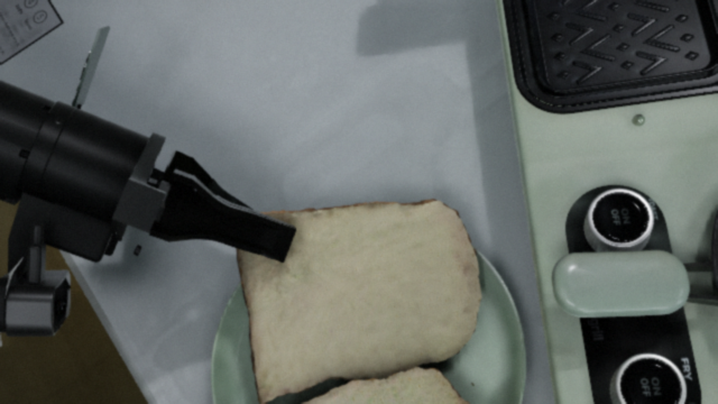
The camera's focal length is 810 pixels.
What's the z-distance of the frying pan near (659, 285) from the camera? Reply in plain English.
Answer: About 37.5 cm.
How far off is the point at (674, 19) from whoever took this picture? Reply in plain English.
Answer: It's about 46.6 cm away.
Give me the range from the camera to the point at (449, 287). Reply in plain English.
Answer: 45.5 cm, roughly.
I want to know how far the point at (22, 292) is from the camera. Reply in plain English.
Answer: Roughly 39.0 cm.
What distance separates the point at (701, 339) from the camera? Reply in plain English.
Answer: The depth is 39.6 cm.
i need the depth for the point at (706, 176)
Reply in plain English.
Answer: Its depth is about 42.4 cm.
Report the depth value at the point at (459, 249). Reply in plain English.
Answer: About 45.5 cm from the camera.
